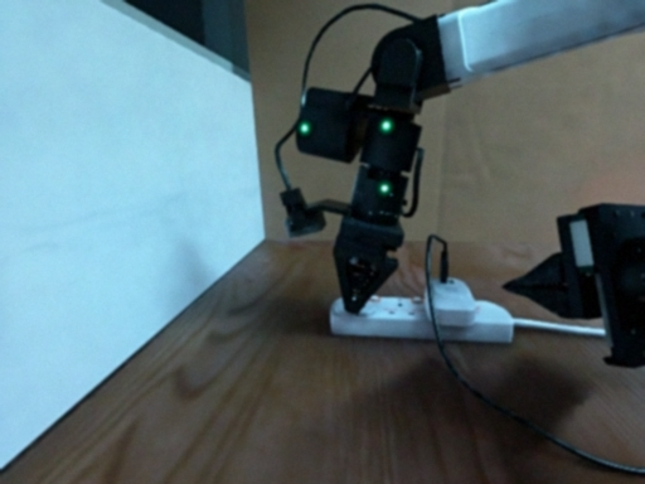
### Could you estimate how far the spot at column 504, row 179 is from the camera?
The spot at column 504, row 179 is at a depth of 77.5 cm.

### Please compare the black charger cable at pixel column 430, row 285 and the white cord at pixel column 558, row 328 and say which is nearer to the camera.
Of the two, the black charger cable at pixel column 430, row 285 and the white cord at pixel column 558, row 328, the one nearest the camera is the black charger cable.

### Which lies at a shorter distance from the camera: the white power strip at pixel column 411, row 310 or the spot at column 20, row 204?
Of the white power strip at pixel column 411, row 310 and the spot at column 20, row 204, the shallower in depth is the spot at column 20, row 204.

